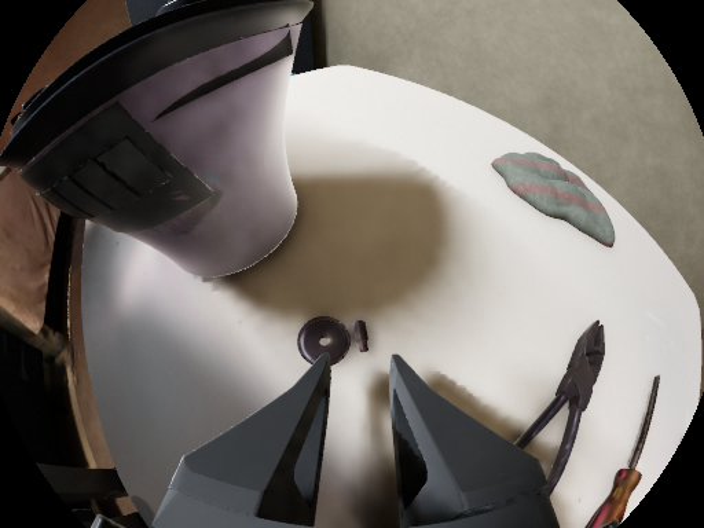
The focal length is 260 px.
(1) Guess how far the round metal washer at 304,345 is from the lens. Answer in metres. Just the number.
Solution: 0.141
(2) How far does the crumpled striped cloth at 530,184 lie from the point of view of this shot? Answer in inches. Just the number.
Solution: 8.0
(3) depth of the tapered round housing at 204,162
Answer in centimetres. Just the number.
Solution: 7.8
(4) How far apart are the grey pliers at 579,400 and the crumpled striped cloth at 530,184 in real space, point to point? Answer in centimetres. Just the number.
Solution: 19.7
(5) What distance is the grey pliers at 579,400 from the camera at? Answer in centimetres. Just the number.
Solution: 10.1
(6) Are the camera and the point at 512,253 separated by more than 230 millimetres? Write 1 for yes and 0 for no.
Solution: 0
